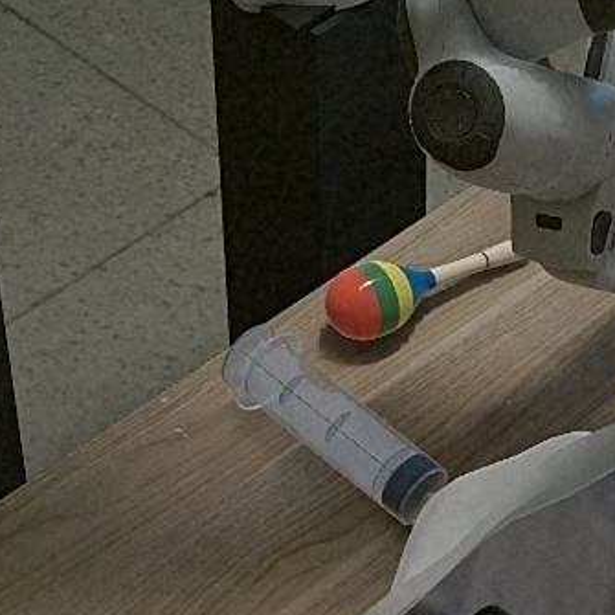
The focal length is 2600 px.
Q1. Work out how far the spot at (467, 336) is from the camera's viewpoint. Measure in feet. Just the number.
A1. 6.5

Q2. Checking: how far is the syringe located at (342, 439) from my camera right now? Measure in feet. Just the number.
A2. 6.0

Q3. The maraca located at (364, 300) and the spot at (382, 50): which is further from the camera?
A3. spot at (382, 50)

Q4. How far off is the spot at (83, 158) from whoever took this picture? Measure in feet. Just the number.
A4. 11.3

